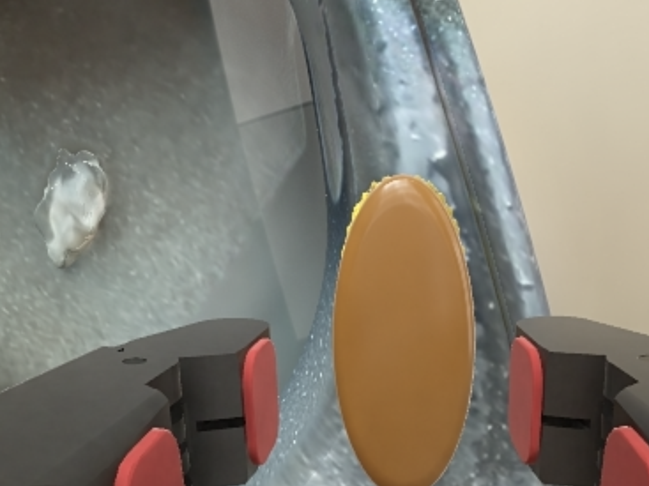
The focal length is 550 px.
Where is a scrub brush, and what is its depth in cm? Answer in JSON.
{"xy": [393, 375], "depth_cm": 20.8}
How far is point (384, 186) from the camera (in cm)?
21.2
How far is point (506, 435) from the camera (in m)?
0.248
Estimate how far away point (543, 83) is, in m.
1.132
